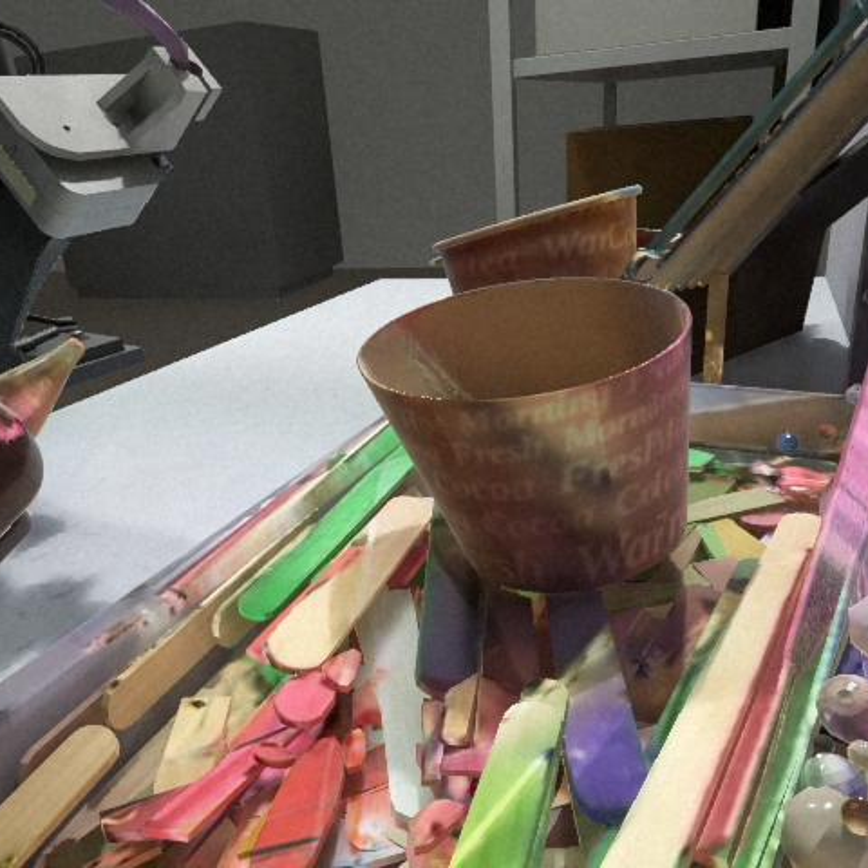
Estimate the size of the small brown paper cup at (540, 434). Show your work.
Physical span ≈ 5.9 cm
Edge pixels: (396, 434), (688, 434)
Apparent span = 688 - 396 = 292 px
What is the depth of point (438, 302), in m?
0.198
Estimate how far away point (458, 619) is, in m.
0.164
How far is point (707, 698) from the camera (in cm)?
12.4
